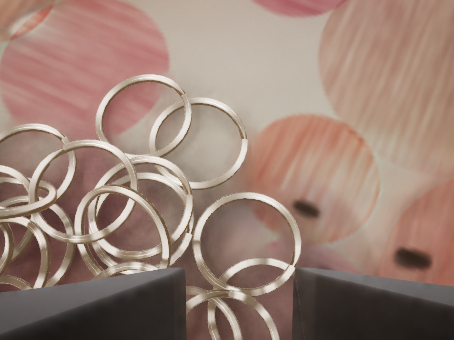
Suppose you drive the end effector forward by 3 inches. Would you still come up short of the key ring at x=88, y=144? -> no
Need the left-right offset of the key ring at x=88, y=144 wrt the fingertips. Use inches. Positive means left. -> 1.3
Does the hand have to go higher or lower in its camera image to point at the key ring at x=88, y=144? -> up
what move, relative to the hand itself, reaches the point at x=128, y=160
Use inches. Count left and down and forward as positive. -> [1.0, -0.4, 2.0]
